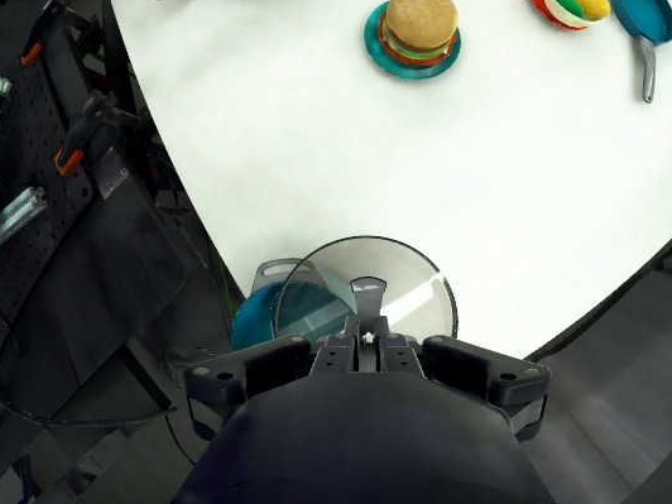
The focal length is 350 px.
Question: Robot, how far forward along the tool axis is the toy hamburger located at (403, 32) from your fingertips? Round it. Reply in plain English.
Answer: Roughly 9 cm ahead of the tips.

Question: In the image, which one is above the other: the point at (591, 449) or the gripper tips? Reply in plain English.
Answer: The gripper tips appear above the point at (591, 449) in the image.

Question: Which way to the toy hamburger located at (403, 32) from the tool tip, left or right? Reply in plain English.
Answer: The answer is right.

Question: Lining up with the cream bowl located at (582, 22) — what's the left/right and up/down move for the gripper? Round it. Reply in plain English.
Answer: Shift it 23 cm right and 28 cm up.

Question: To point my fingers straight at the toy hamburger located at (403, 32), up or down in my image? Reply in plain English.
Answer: Should be up.

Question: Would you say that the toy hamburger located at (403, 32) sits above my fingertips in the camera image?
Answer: Yes.

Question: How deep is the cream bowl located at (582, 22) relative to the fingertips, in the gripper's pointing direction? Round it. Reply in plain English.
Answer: About 10 cm, forward only.

